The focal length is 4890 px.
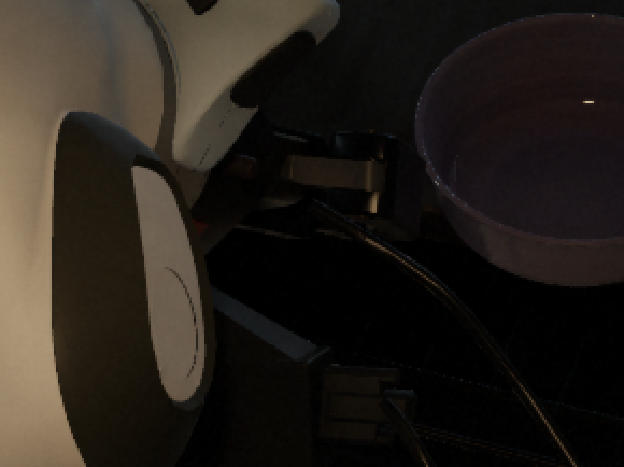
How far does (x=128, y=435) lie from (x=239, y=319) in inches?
5.16

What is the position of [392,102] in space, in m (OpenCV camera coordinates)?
(0.030, -0.048, 1.804)

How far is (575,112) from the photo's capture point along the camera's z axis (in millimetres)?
1787

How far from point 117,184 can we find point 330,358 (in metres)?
0.141

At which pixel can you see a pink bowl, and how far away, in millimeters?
(601, 128), 1784 millimeters

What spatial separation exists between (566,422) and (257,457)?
47.1cm

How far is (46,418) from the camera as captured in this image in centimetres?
135.6

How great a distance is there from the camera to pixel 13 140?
136.0cm

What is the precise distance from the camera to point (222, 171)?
1.515 meters

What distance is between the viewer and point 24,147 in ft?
4.475

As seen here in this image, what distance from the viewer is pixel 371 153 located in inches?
61.55

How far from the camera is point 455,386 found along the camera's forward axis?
193.6cm

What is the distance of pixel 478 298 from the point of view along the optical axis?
1.988 m

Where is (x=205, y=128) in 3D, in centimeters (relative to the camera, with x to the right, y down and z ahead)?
(-3.2, -3.2, 147.2)

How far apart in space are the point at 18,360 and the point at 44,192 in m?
0.049
